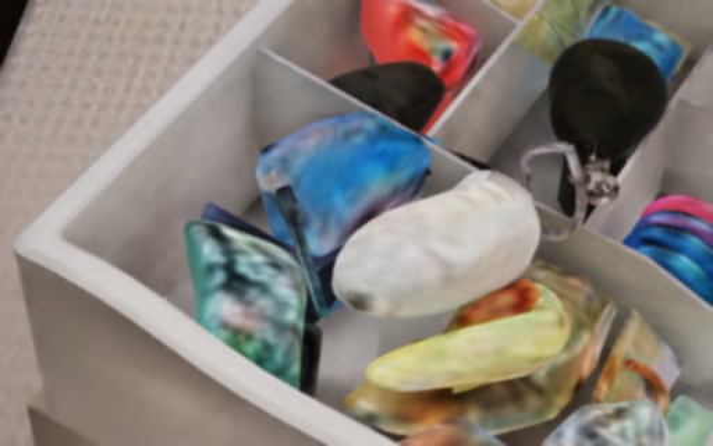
**Question:** Tell me how far it is between the mottled green chunk at x=236, y=283 and the metal keychain at x=582, y=172. [inches]
**Answer:** 3.3 inches

**Question:** Could you estimate how far the mottled green chunk at x=236, y=283 is from the camera in inches?
**Answer:** 15.1 inches

**Question:** Depth estimate for the metal keychain at x=582, y=172, please. [inches]
**Answer:** 15.6 inches

**Question:** the spot at pixel x=525, y=42 further from lens than the spot at pixel x=432, y=364
**Answer:** yes

**Question:** I need the actual distance from the spot at pixel x=158, y=53 to the spot at pixel x=603, y=296, not the on-screen one. [inches]
**Answer:** 16.5 inches

**Question:** How far away does the spot at pixel x=531, y=206 sit from the point where this was shot in inches?
**Answer:** 15.4 inches

**Question:** Which has the larger distance to the camera, the spot at pixel x=158, y=53 or the spot at pixel x=599, y=358?
**Answer:** the spot at pixel x=158, y=53

